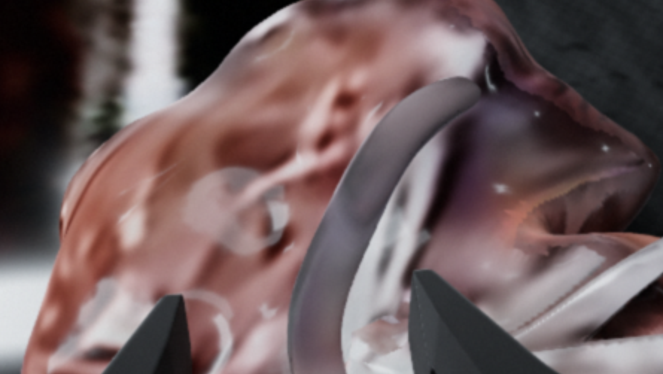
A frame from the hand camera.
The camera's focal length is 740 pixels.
- In the actual world, the point at column 274, row 60 is how far from the point at column 249, row 234?
1. 3.6 cm
2. 5.2 cm
- 2
- quick q: the point at column 335, row 169 farther from cam than the point at column 419, row 105?
1. No
2. Yes
- 2
- Need the farther of the point at column 78, row 215 and the point at column 274, row 60 from the camera.
1. the point at column 78, row 215
2. the point at column 274, row 60
- 2
- Which is more close to camera, the point at column 33, row 257 or the point at column 249, row 234?
1. the point at column 249, row 234
2. the point at column 33, row 257
- 1
- Depth reading at the point at column 133, row 69?
1. 6.8 cm
2. 12.3 cm
3. 39.9 cm
4. 22.2 cm
- 4
